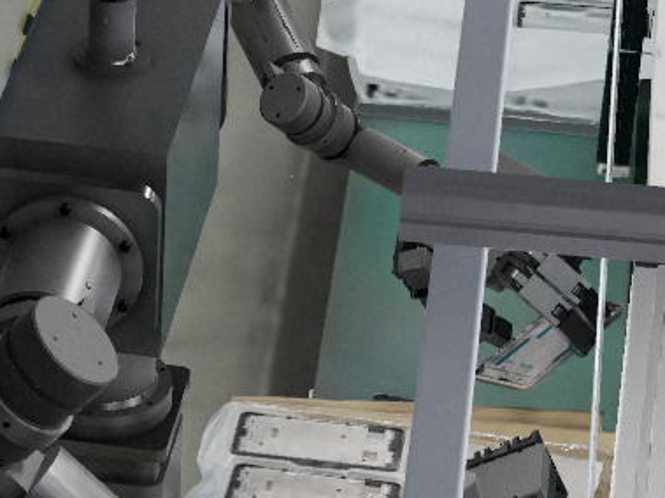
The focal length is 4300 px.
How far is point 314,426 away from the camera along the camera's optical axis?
4341 millimetres

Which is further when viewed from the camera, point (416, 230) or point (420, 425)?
point (416, 230)

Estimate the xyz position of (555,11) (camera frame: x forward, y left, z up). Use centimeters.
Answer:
(555.8, -28.7, 30.7)

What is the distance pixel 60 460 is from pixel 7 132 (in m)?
0.330

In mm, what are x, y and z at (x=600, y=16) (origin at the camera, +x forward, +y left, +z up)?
(5552, -346, 300)

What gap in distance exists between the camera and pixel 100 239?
378.3 cm

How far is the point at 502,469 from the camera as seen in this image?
12.970 ft

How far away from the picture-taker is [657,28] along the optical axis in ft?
15.069

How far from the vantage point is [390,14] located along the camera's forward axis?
551.8cm

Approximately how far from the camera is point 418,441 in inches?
109.81

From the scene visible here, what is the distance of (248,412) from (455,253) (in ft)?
4.538

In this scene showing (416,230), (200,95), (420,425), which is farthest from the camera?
(200,95)

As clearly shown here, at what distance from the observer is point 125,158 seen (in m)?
3.804

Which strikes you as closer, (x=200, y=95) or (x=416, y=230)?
(x=416, y=230)

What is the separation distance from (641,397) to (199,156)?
1051 millimetres

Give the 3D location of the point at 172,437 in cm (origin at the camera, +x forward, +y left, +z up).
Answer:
(410.7, 15.3, -18.0)

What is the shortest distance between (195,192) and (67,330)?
44.7 centimetres

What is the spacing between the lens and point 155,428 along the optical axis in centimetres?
409.7

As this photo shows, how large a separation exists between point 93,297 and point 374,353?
117.8 cm

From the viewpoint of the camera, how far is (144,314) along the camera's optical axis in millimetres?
3837

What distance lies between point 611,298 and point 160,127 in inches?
49.61

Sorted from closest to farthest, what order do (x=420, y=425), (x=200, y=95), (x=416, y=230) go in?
(x=420, y=425) < (x=416, y=230) < (x=200, y=95)
